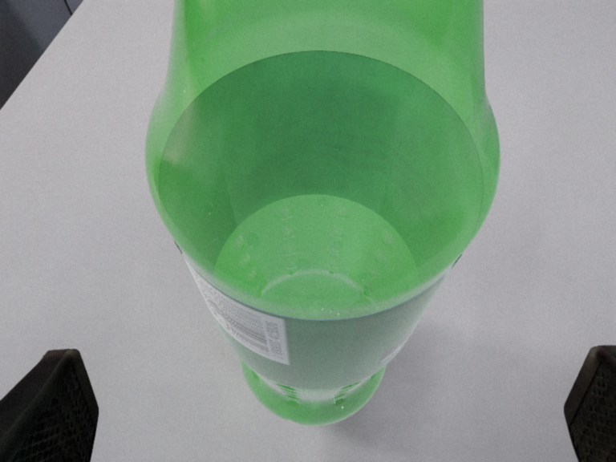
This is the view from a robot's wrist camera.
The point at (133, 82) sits 27.2 cm from the gripper's fingertips.
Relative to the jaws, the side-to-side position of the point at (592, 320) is 13.3 cm to the right.
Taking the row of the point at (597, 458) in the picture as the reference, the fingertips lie above it.
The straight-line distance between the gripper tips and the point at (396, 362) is 14.2 cm.
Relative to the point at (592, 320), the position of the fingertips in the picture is lower.
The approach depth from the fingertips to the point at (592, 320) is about 11.0 cm.
